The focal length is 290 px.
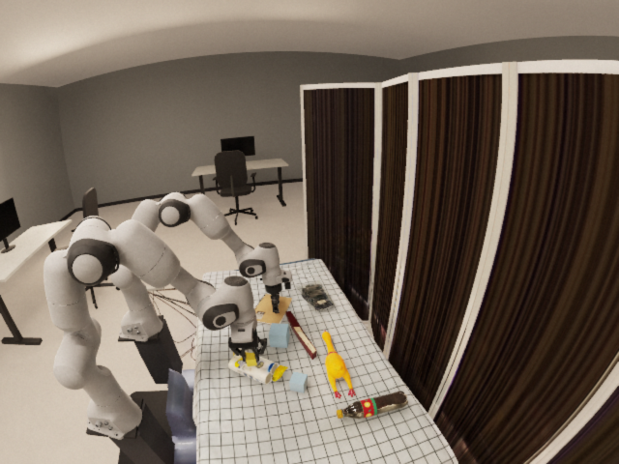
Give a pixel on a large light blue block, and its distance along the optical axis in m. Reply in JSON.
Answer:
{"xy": [277, 336], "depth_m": 1.079}

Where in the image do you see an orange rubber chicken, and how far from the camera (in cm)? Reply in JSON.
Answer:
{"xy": [334, 371], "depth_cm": 92.6}

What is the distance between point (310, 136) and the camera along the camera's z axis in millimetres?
1686

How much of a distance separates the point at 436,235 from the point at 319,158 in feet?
3.032

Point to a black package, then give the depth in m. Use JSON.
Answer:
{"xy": [319, 296], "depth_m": 1.371}

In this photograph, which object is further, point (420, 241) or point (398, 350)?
point (398, 350)

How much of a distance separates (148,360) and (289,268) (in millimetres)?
928

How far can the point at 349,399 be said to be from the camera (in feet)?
2.831

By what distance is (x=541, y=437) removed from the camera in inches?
17.58

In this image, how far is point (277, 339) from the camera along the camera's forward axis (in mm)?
1086

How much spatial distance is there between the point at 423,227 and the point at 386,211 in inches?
17.16

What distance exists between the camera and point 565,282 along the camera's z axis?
1.524ft

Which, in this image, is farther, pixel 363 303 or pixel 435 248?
pixel 363 303

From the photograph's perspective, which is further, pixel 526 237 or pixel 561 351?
pixel 526 237

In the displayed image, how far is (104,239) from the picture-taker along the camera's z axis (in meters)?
0.519

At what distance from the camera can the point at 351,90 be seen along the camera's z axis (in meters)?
1.478

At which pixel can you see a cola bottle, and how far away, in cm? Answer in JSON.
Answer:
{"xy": [361, 412], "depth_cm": 76.3}

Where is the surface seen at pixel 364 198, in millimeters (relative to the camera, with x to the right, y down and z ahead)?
(322, -197, 1703)

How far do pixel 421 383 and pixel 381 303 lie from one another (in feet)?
1.910

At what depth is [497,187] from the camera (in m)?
0.684

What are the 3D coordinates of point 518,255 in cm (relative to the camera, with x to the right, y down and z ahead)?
(54.7, 6.2, 63.1)

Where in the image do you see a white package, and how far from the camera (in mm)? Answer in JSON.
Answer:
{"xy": [269, 367], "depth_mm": 950}
